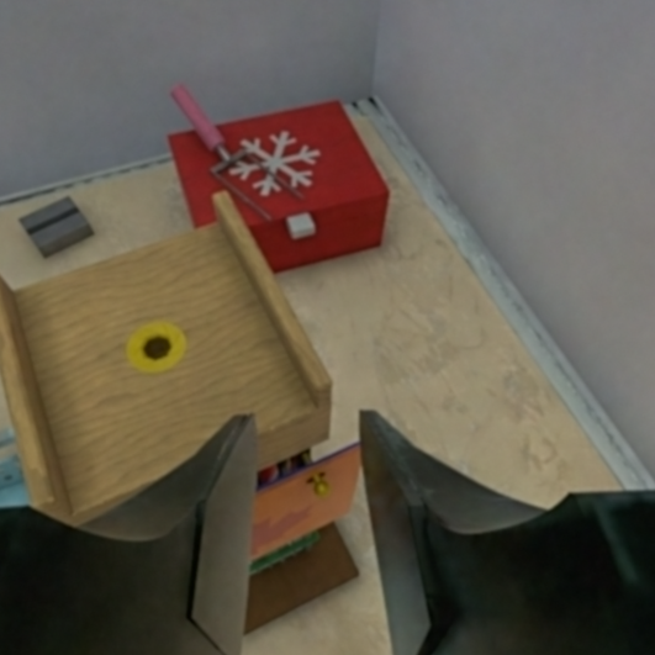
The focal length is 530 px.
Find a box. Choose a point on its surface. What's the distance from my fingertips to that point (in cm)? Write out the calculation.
Where the fingertips would meet: pixel (305, 408), depth: about 14.6 cm
Box: pixel (329, 175), depth: about 61.6 cm
Ahead = object depth - fingertip depth = 61.6 - 14.6 = 47.0 cm
Right of the fingertips: about 1.3 cm
Down from the fingertips: about -24.9 cm
Distance = sqrt(ahead^2 + right^2 + down^2) = sqrt(47.0^2 + 1.3^2 + (-24.9)^2) = 53.2 cm
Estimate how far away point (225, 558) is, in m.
0.104
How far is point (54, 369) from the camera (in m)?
0.211
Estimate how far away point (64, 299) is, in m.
0.227
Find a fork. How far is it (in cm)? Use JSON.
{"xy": [185, 96], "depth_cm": 59.6}
